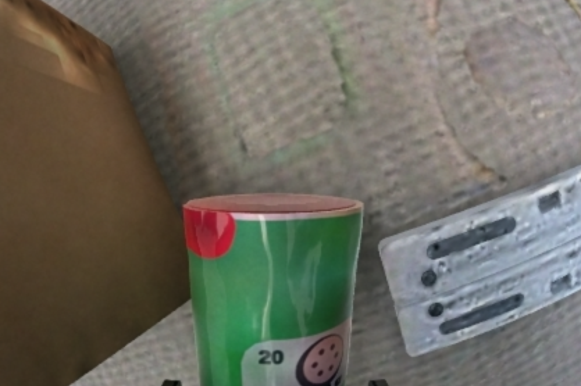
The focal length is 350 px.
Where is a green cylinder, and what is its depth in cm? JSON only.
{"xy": [266, 261], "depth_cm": 11.0}
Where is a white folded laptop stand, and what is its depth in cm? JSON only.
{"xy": [445, 290], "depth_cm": 15.1}
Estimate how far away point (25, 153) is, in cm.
8.8
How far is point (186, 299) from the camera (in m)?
0.16
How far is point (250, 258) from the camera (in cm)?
11.1
